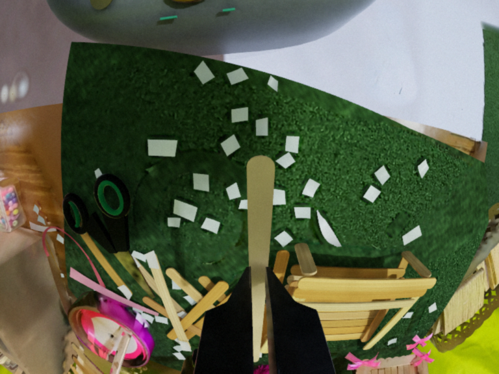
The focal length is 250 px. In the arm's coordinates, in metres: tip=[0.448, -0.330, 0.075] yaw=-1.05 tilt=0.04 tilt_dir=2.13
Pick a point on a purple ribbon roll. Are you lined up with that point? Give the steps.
Purple ribbon roll: at (147, 334)
Where the gripper would land: (258, 205)
Gap right in the picture ≈ -0.107 m
Gap up in the picture ≈ -0.138 m
Picture right, in the arm's axes = (cos(yaw), sin(yaw)) = (cos(-1.05), sin(-1.05)) = (0.498, -0.867)
Picture up, in the arm's axes = (-sin(yaw), cos(yaw)) = (0.867, 0.498)
Move = gap right × picture right + gap up × picture up = -0.107 × (0.498, -0.867) + (-0.138) × (0.867, 0.498) = (-0.173, 0.024) m
New position = tip + move = (0.448, -0.330) + (-0.173, 0.024) = (0.275, -0.306) m
Length of the move = √((-0.173)² + 0.024²) = 0.175 m
Lined up (within 0.02 m)? 0.175 ≥ 0.02, so no
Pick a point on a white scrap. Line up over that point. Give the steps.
White scrap: at (260, 128)
Where the gripper would land: (258, 205)
Gap right in the picture ≈ 0.001 m
Gap up in the picture ≈ 0.052 m
Picture right, in the arm's axes = (cos(yaw), sin(yaw)) = (cos(-1.05), sin(-1.05)) = (0.498, -0.867)
Picture up, in the arm's axes = (-sin(yaw), cos(yaw)) = (0.867, 0.498)
Move = gap right × picture right + gap up × picture up = 0.001 × (0.498, -0.867) + 0.052 × (0.867, 0.498) = (0.046, 0.025) m
New position = tip + move = (0.448, -0.330) + (0.046, 0.025) = (0.494, -0.305) m
Length of the move = √(0.046² + 0.025²) = 0.052 m
Already lined up (within 0.02 m)? 0.052 ≥ 0.02, so no
